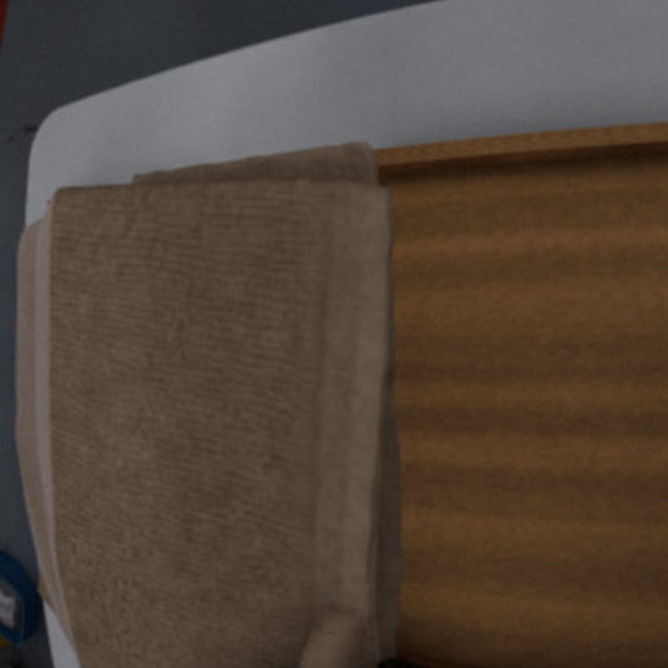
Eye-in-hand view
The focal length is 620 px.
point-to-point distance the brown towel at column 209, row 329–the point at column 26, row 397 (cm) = 16.8
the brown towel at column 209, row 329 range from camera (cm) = 12.7
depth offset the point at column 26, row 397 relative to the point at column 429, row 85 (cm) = -3.9
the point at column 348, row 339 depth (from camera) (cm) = 11.6
